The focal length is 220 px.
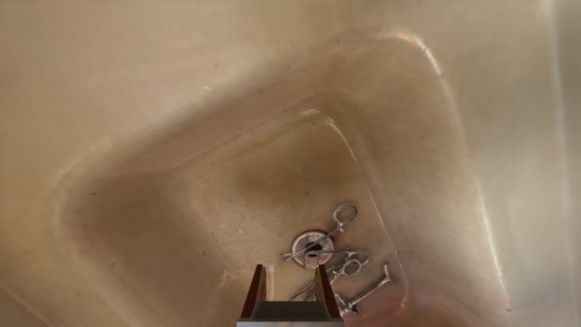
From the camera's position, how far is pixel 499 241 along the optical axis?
0.185 metres

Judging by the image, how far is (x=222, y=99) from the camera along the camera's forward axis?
0.142 metres

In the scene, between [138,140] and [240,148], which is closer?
[138,140]

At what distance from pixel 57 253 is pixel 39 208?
41 millimetres

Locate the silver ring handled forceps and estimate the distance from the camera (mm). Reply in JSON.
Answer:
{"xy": [331, 282], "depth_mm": 301}

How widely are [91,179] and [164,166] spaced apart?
0.060m

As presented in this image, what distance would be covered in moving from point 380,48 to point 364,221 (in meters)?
0.214

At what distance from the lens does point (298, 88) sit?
0.181m

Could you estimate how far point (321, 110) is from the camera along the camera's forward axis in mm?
239

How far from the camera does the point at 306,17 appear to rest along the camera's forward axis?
0.417 feet

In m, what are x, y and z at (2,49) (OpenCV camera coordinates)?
(-0.167, -0.066, 0.126)

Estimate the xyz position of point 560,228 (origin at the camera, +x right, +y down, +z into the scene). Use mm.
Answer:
(228, 55, 183)

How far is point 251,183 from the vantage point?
0.263 meters

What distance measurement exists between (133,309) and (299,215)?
188mm

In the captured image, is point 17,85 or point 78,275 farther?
point 78,275

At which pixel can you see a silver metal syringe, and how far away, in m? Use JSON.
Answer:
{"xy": [347, 307], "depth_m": 0.316}

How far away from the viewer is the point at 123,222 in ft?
0.683

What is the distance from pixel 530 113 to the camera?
15.1 centimetres

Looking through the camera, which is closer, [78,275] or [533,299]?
[78,275]
